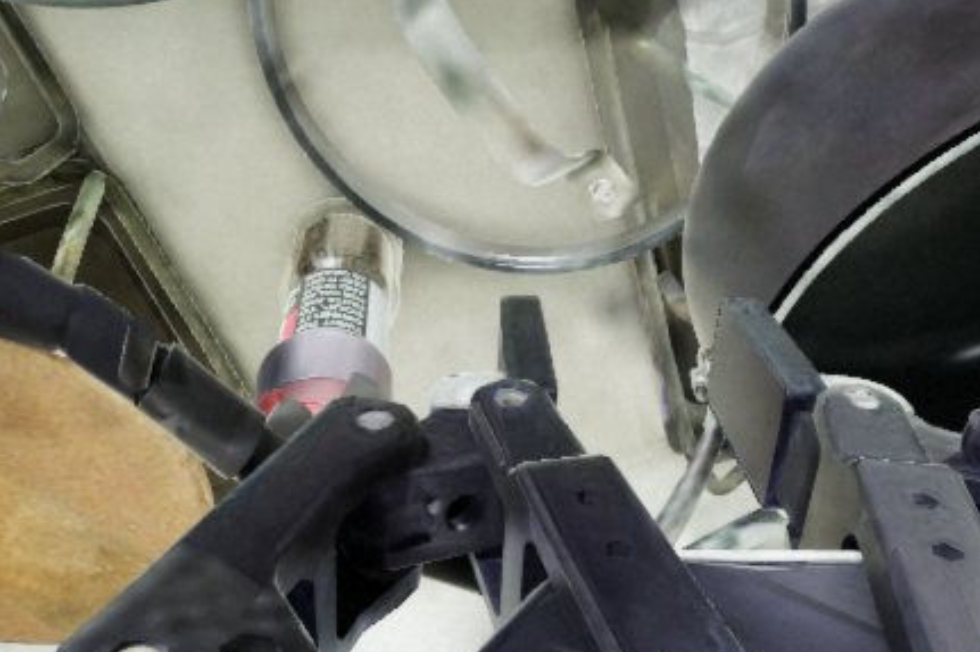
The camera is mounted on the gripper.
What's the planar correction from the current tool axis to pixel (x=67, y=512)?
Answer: 18.5 cm left, 14.2 cm down
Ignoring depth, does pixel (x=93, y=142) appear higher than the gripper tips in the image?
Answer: yes
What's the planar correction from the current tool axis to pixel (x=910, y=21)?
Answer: 7.2 cm right, 4.9 cm up
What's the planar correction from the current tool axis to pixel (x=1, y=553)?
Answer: 21.9 cm left, 16.6 cm down
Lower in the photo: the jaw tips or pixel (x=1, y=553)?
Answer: pixel (x=1, y=553)
